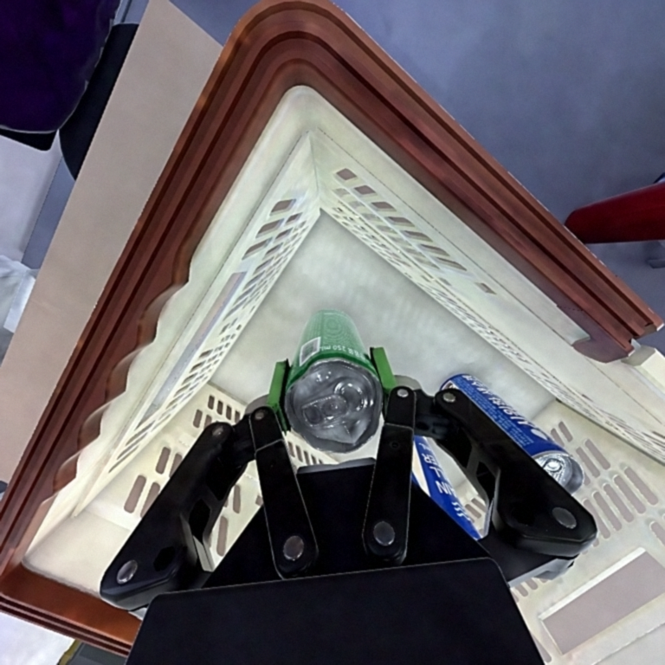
**Question:** Given 9 cm, is the green drink can @ (343, 395) nearer the camera than that?
**Answer:** No

**Question:** Given point (163, 513) and point (112, 12), return the one farther from the camera.
**Answer:** point (112, 12)

**Question:** the camera and point (357, 119) more than 5 cm apart?
**Answer:** Yes

**Question:** Find the distance between point (53, 413) and the camera. In centimetres, please.
**Answer:** 8.5

**Question:** From the camera, how far is point (474, 480) (centimetres)?
**Answer:** 10.0

